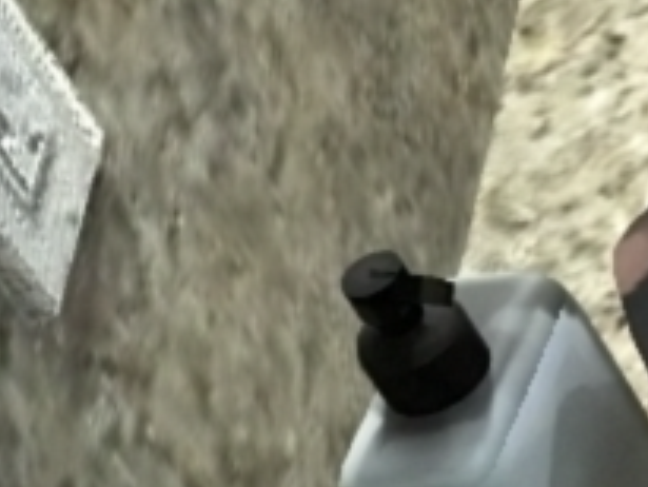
The distance from the camera to the spot at (x=551, y=200) is 154.5 centimetres.
The distance from the camera to the spot at (x=542, y=317) is 117.9 centimetres.
The distance from the camera to the spot at (x=440, y=460) is 115.6 centimetres.
The distance from the camera to the spot at (x=586, y=251) is 151.9 centimetres.
The distance from the camera to the spot at (x=384, y=460) is 116.4 centimetres.
The distance from the camera to the spot at (x=497, y=197) is 155.9 centimetres.
